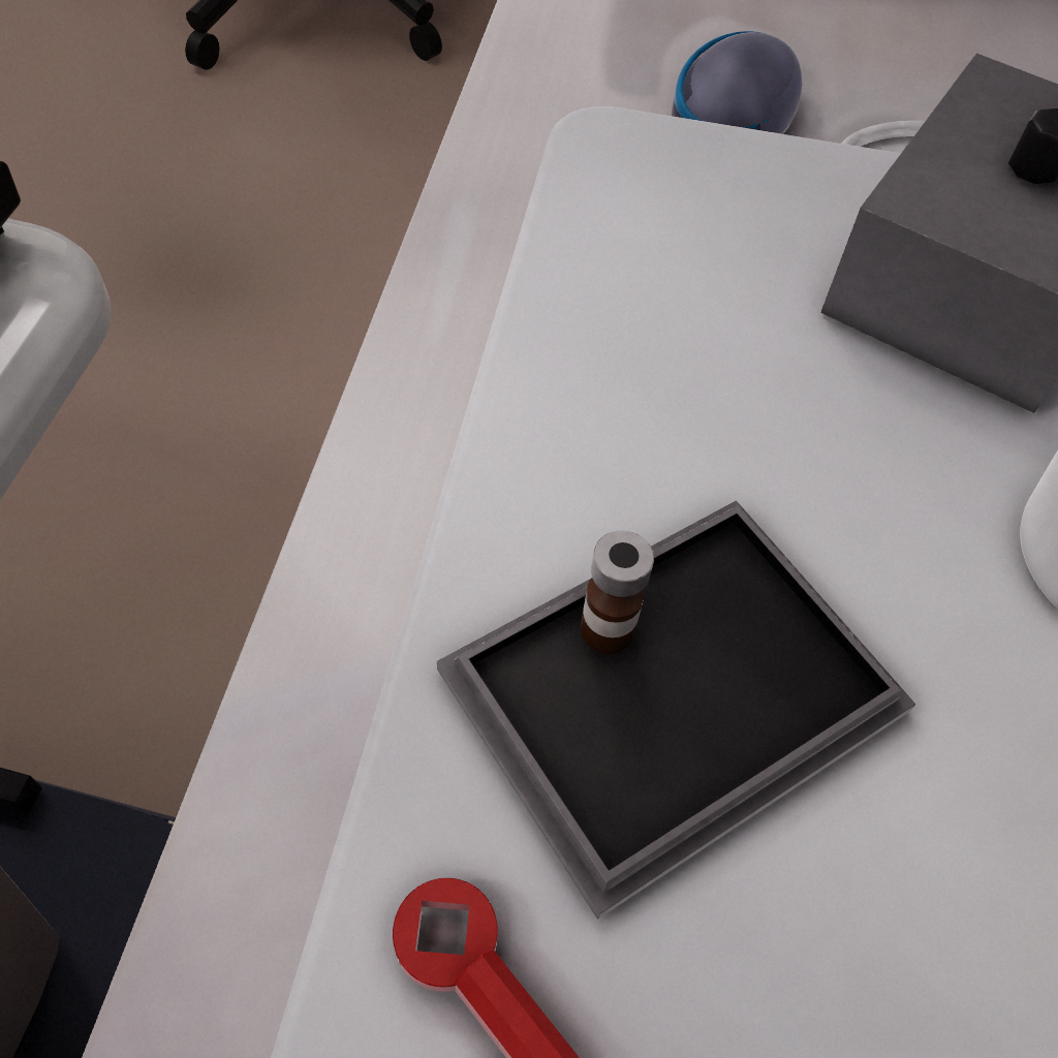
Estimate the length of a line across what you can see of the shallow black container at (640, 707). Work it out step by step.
Actual size ≈ 10.9 cm
Edge pixels: (515, 791), (817, 591)
Size in the image = sqrt((817 - 515)^2 + (791 - 591)^2) = 362 px
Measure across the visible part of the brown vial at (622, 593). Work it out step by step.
Actual size ≈ 1.6 cm
Edge pixels: (587, 586), (643, 597)
Size in the image = sqrt((643 - 587)^2 + (597 - 586)^2) = 57 px
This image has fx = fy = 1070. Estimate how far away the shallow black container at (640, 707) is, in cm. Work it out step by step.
Distance = focal length * actual size / size in the image = 1070 * 10.9 / 362 = 32.2 cm
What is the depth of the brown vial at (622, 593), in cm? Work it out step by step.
Distance = focal length * actual size / size in the image = 1070 * 1.6 / 57 = 30.0 cm
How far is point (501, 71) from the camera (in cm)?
57.6
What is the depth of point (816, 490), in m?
0.359
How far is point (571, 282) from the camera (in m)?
0.408
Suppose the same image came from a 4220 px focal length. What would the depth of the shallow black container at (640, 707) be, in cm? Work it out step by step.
Distance = focal length * actual size / size in the image = 4220 * 10.9 / 362 = 127.1 cm
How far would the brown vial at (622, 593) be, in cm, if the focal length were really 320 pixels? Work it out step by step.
Distance = focal length * actual size / size in the image = 320 * 1.6 / 57 = 9.0 cm
